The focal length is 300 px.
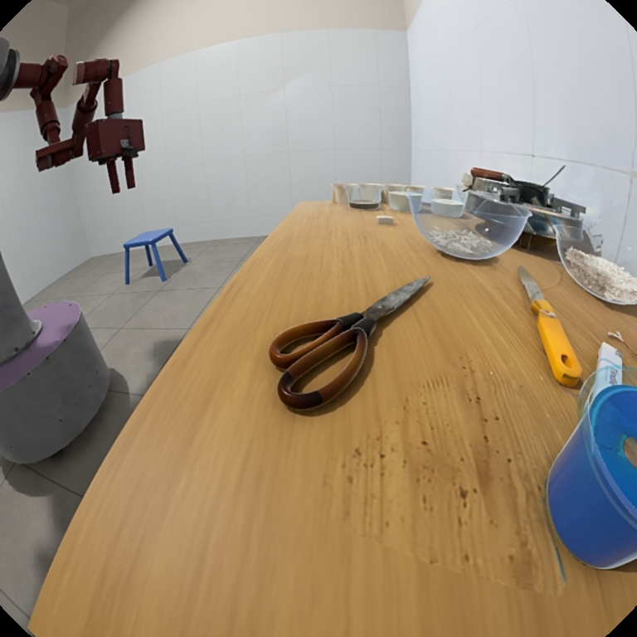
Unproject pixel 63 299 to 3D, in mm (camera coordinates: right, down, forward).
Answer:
(-1868, -143, 1595)

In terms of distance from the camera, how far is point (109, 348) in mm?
1060

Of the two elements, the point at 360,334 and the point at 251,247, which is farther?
the point at 251,247

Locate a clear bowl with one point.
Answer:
(491, 235)

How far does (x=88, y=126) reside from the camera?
1.254ft

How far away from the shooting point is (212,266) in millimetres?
1802

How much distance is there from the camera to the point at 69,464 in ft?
1.852

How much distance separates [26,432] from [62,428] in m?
0.118

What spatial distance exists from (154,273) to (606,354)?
2.165 meters

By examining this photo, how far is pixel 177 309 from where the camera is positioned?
4.349 feet

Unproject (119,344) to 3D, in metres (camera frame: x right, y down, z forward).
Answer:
(-0.872, 0.114, 1.086)

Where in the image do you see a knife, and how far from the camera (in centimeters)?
(546, 318), 21.3 centimeters

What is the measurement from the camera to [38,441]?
497mm

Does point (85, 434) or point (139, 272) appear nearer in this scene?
point (85, 434)

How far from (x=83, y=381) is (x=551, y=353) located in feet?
3.277

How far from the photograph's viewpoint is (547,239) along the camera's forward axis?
40.0 cm

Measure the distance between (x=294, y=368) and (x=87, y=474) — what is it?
820mm

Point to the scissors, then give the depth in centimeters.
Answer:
(296, 366), 18.4 centimeters

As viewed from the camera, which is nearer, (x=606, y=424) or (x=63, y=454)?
(x=606, y=424)

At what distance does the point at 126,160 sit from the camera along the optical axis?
0.522 metres
